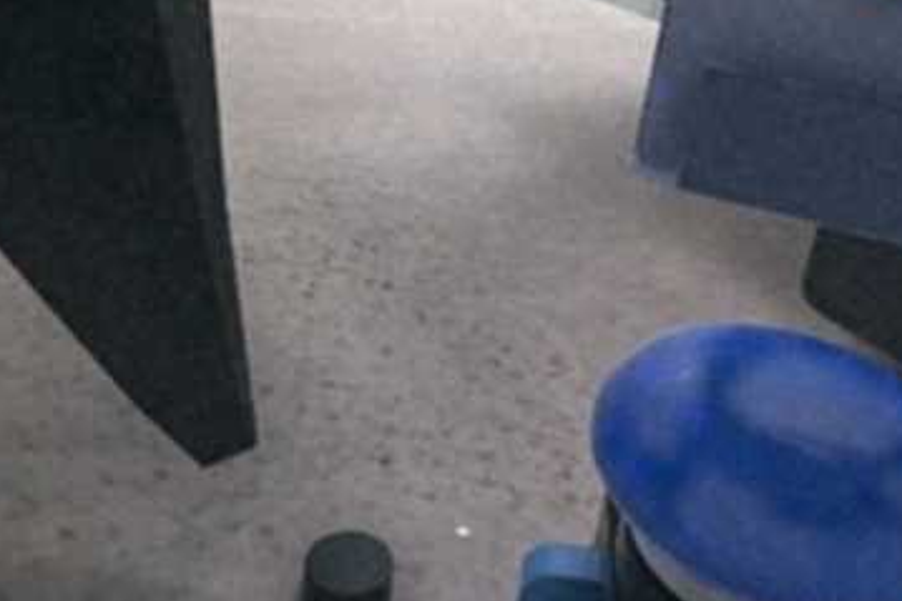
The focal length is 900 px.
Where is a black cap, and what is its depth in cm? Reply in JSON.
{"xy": [340, 567], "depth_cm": 14.0}
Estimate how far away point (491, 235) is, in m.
0.287
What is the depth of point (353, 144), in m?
0.345
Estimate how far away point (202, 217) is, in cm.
13.1
